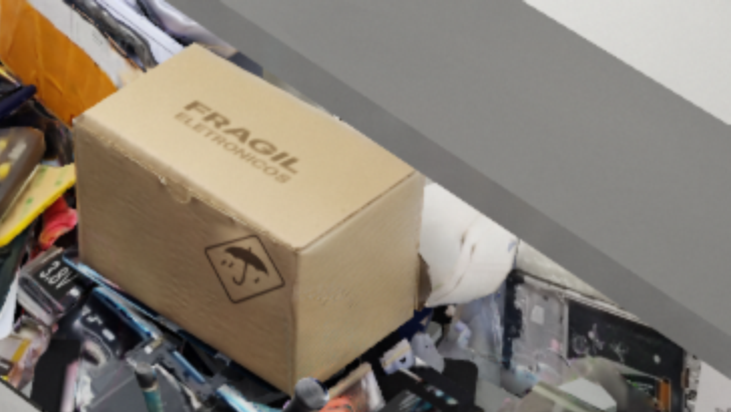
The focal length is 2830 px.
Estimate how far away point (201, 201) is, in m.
1.579
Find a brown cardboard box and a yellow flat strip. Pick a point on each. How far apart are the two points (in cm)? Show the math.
Brown cardboard box: at (318, 256), depth ≈ 155.5 cm
Yellow flat strip: at (55, 181), depth ≈ 177.0 cm
Offset across the image ≈ 15.7 cm
Depth offset = 177.0 - 155.5 = 21.5 cm
Distance = √(offset across the image² + depth offset²) = √(15.7² + 21.5²) = 26.6 cm
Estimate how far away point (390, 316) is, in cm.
164.3
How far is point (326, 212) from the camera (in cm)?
156.2
